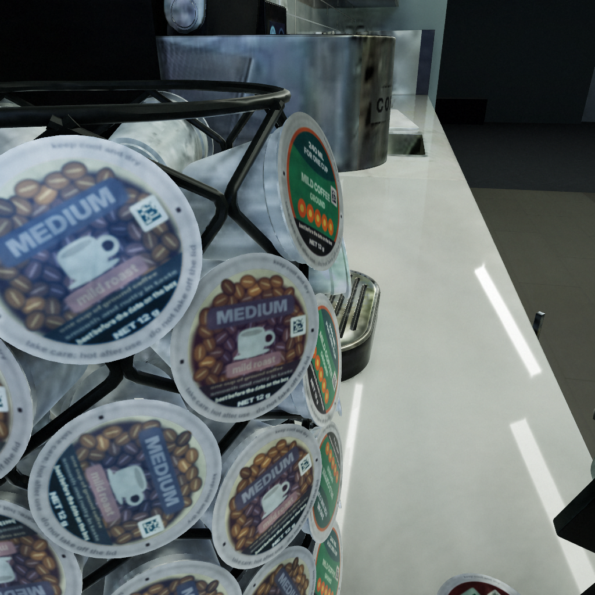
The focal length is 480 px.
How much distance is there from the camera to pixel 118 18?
349 millimetres

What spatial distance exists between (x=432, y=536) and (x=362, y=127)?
29.0 cm

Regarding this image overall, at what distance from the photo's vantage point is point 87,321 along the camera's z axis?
0.108m

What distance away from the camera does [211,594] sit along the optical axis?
0.163 m

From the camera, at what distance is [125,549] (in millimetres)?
138

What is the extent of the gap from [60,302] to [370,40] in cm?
31.1

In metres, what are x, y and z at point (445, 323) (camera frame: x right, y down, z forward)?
(0.174, 0.031, 0.565)

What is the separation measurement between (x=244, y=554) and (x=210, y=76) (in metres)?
0.315

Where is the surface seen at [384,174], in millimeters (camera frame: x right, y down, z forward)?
(230, -324, 1269)

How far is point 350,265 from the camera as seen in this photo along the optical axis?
28.43 inches

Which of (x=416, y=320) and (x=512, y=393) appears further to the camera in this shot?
(x=416, y=320)

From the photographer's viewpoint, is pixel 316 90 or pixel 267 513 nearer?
pixel 267 513

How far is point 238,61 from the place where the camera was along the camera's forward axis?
342mm

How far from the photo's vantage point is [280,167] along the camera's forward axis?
13.4cm

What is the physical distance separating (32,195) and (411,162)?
141.7 centimetres

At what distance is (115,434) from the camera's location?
0.416 feet

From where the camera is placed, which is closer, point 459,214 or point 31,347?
point 31,347
